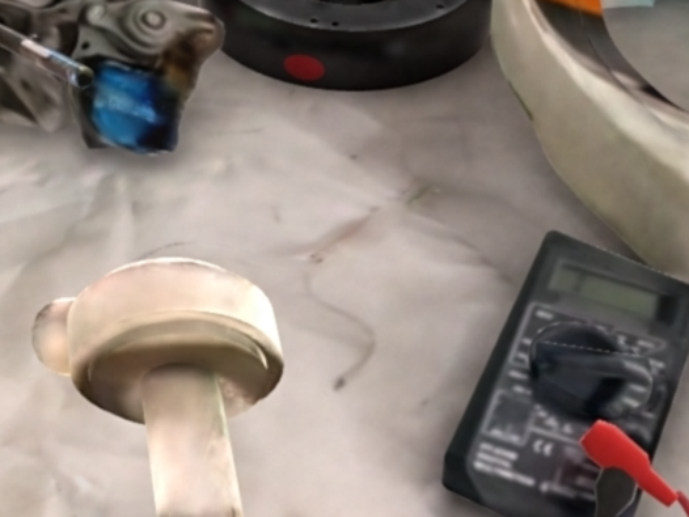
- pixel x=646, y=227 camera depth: 52.3 centimetres.
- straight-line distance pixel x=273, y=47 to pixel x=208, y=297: 47.2 centimetres.
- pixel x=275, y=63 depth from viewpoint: 62.0 centimetres.
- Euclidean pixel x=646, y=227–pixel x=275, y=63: 20.8 centimetres.
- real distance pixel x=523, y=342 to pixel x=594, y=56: 14.6 centimetres.
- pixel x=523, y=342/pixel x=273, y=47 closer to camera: Pixel x=523, y=342.
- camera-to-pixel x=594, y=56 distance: 53.9 centimetres.
